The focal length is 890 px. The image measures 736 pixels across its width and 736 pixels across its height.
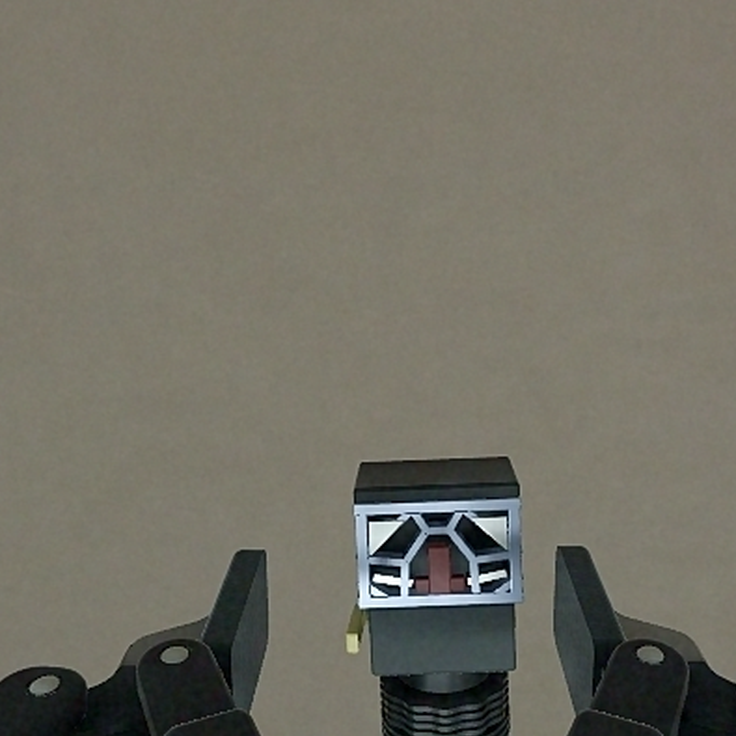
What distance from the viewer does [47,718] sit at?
0.434ft

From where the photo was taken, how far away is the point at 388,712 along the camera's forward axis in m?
0.199

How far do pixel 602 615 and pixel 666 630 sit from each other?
0.012 m

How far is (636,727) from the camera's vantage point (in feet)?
0.391

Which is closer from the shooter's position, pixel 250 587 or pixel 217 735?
pixel 217 735

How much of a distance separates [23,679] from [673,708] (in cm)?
9.7

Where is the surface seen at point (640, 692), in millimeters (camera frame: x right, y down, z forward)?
(40, 48, 132)

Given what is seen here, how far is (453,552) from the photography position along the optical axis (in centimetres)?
19.2

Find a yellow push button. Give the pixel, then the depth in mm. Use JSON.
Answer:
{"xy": [455, 511], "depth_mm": 187}

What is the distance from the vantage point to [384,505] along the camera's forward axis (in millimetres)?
187

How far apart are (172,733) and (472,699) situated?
0.089 meters

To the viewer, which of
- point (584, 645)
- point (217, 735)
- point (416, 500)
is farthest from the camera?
point (416, 500)

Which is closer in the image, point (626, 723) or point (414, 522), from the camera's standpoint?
point (626, 723)

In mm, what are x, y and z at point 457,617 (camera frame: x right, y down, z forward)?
(19, 53, 191)

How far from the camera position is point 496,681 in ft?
0.651

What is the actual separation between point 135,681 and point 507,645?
80mm

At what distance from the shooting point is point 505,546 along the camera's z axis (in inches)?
7.37

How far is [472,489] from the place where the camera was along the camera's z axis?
0.186 meters
